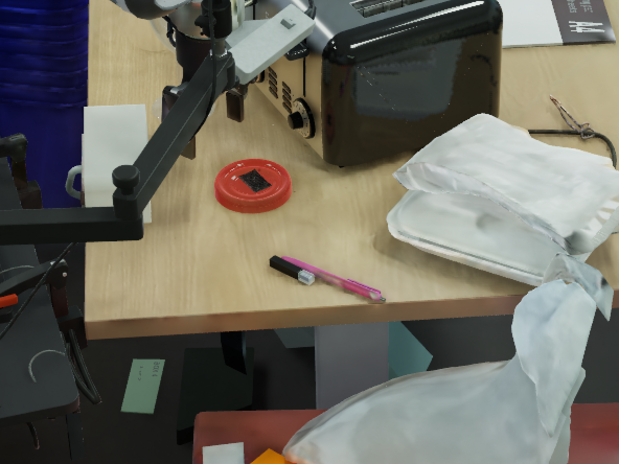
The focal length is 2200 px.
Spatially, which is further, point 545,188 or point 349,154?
point 349,154

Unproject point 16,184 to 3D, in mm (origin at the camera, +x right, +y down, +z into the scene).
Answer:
(-354, -57, 2660)

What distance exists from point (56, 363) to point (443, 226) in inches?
18.52

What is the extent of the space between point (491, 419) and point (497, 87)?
0.492 m

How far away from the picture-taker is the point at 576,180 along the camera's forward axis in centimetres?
248.8

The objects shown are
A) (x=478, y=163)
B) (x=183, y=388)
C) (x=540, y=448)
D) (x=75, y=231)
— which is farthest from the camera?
(x=183, y=388)

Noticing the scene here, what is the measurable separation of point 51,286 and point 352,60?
0.447 m

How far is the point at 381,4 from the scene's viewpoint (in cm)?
266.2

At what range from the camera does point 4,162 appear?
2660mm

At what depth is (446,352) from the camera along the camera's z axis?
3.556 metres

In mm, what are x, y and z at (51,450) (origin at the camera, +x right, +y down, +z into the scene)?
(-396, 337, 3388)

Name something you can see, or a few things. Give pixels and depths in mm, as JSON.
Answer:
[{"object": "pink pen", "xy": [359, 287], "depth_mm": 2480}, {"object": "wire", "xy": [580, 125], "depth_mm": 2733}, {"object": "white plastic bag", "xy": [504, 172], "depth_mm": 2491}, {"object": "red round lid", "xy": [273, 189], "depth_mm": 2628}, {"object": "black usb stick", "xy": [304, 275], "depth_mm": 2498}]

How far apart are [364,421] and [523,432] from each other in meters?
0.182

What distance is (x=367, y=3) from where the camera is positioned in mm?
2652

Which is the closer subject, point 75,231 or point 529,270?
point 75,231

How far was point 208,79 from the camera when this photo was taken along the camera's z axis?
203.8cm

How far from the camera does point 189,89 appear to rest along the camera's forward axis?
79.76 inches

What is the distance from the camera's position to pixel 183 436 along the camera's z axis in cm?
338.5
